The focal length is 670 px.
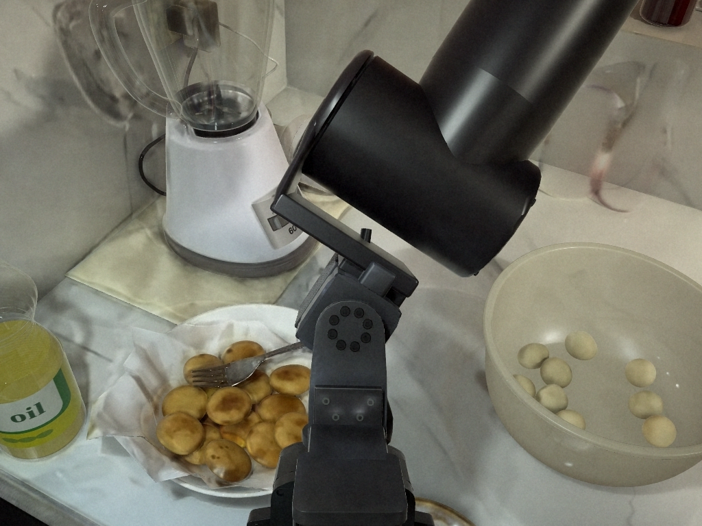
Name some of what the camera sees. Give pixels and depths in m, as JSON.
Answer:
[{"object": "metal fork", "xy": [238, 370], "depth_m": 0.648}, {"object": "raw dough ball", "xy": [641, 408], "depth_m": 0.646}, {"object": "fritter", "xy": [219, 453], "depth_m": 0.582}]

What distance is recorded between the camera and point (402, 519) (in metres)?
0.266

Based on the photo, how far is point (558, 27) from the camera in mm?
333

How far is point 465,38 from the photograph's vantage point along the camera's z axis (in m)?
0.347

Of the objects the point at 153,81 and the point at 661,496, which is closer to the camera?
the point at 661,496

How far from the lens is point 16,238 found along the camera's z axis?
679 mm

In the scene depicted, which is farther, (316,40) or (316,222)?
(316,40)

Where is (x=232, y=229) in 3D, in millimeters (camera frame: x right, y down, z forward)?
(-131, -38, 744)

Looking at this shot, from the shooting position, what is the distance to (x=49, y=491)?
58.3 centimetres

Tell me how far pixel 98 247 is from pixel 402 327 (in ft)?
1.225

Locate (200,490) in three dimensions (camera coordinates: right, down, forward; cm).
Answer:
(-12.0, 18.2, 53.9)

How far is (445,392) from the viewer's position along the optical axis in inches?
26.70

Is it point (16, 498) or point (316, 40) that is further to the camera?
point (316, 40)

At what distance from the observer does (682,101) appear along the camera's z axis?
837 mm

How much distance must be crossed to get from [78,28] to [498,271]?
52.7 centimetres

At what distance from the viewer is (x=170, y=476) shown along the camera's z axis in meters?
0.524

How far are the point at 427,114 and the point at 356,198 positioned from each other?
0.189 feet

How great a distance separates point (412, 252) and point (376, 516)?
57.7cm
